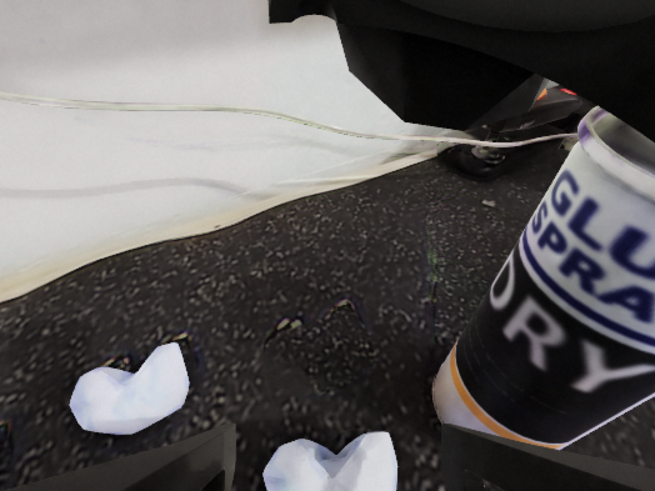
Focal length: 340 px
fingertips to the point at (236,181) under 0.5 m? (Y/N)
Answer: Y
